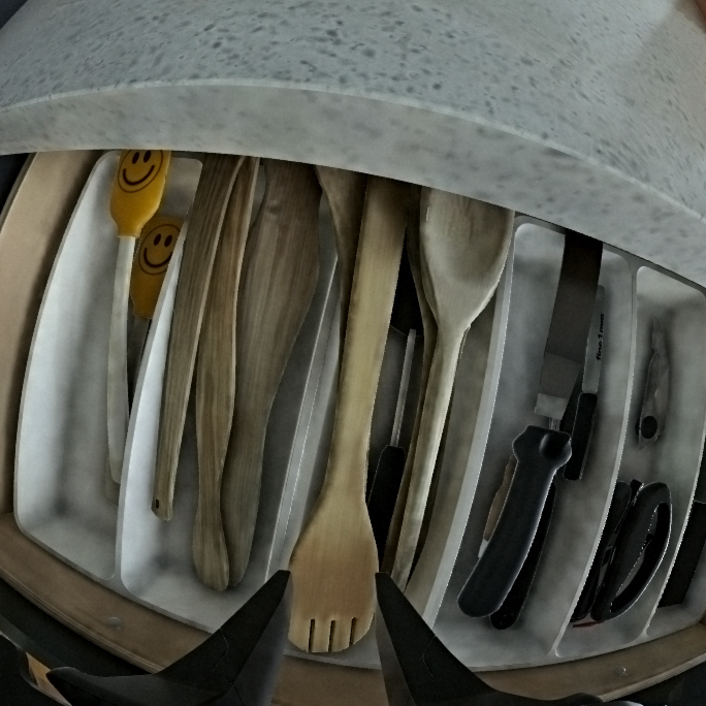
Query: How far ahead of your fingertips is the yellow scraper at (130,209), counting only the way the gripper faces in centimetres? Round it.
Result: 11 cm forward.
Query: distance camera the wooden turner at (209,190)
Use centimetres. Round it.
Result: About 19 cm from the camera.
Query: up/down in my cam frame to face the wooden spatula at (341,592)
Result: In the picture, down.
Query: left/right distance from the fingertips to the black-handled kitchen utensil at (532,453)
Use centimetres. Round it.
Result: Best guess: 10 cm right.
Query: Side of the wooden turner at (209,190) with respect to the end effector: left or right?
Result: Hmm, left.
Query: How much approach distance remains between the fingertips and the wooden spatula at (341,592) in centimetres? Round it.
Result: The wooden spatula at (341,592) is 6 cm ahead.
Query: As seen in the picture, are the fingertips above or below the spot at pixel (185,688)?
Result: In the picture, the fingertips are above the spot at pixel (185,688).
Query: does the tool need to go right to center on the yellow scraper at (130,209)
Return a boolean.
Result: False
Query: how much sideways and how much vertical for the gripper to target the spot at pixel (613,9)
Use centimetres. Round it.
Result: Needs 13 cm right and 23 cm up to point at the spot at pixel (613,9).
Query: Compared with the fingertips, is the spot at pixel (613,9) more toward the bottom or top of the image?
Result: The spot at pixel (613,9) is nearer the top of the image than the fingertips.
